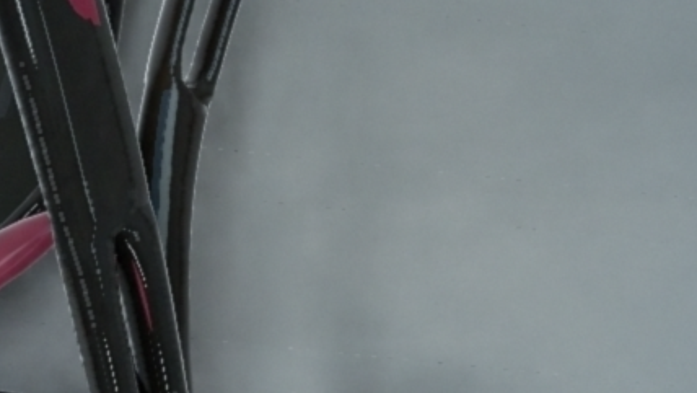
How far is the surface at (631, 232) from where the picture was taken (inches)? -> It's roughly 6.2 in from the lens.
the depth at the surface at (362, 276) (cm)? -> Roughly 16.0 cm.
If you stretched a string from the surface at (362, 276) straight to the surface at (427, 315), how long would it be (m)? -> Roughly 0.009 m.
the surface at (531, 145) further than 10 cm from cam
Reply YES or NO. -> YES
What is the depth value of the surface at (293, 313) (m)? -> The surface at (293, 313) sits about 0.162 m away.
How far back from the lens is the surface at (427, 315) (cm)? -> I'd say 16.2 cm.
